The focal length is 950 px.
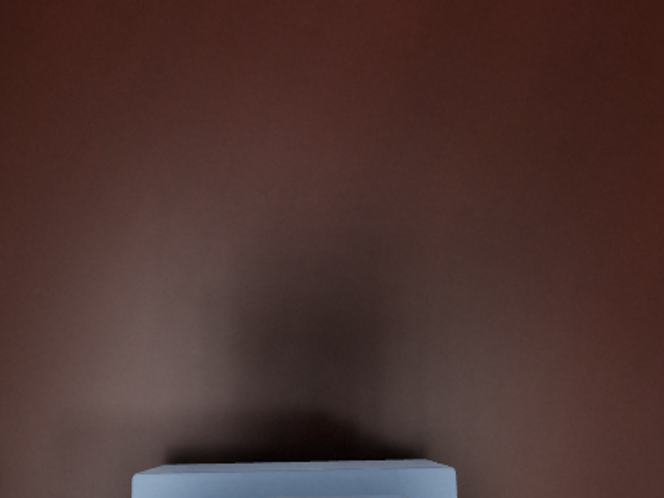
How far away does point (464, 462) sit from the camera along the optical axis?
0.375 ft

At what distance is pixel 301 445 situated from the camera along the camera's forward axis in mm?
114

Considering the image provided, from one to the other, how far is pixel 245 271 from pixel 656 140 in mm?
55

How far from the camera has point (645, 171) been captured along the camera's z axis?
0.397ft

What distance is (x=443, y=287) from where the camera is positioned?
0.118 metres

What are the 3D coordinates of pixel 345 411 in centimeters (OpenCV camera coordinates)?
(0.2, 1.9, 11.5)

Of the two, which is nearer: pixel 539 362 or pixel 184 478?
pixel 184 478

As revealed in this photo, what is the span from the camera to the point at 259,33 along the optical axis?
12.2 cm

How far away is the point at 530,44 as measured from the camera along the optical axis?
12.3cm

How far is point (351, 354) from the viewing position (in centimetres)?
11.6

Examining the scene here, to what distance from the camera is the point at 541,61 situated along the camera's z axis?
0.403 ft

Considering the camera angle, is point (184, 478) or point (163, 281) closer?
point (184, 478)

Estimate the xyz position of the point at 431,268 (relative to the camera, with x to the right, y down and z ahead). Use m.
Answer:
(0.012, 0.002, 0.118)

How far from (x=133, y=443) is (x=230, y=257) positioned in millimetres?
25

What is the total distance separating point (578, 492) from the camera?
0.375ft

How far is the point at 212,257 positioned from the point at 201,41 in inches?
1.11

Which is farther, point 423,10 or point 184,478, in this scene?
point 423,10

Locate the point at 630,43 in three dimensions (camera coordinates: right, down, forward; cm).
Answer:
(3.8, -2.7, 12.4)

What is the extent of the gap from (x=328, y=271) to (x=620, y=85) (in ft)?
0.146

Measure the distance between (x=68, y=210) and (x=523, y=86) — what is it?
0.060 meters

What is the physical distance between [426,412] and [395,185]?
28 mm
